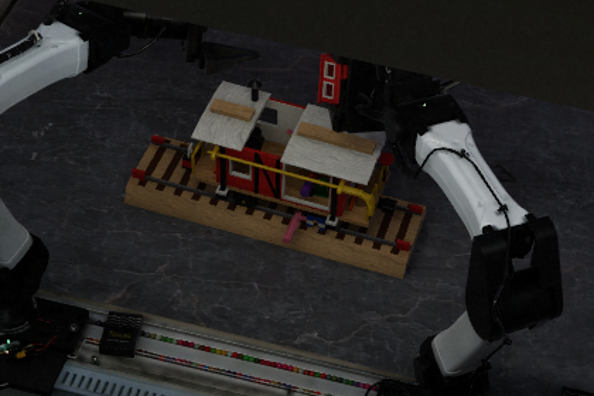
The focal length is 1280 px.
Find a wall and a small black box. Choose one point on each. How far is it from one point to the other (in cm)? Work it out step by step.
Wall: at (273, 184), depth ≈ 181.7 cm
Small black box: at (116, 330), depth ≈ 173.9 cm
Difference in the image plane ≈ 28.1 cm
Depth difference = 181.7 - 173.9 = 7.8 cm
Straight-line distance = √(difference in the image plane² + depth difference²) = √(28.1² + 7.8²) = 29.2 cm
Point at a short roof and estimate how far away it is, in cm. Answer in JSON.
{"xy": [234, 108], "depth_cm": 181.0}
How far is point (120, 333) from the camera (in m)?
1.737
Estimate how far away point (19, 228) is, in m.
1.614
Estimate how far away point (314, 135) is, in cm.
179.2
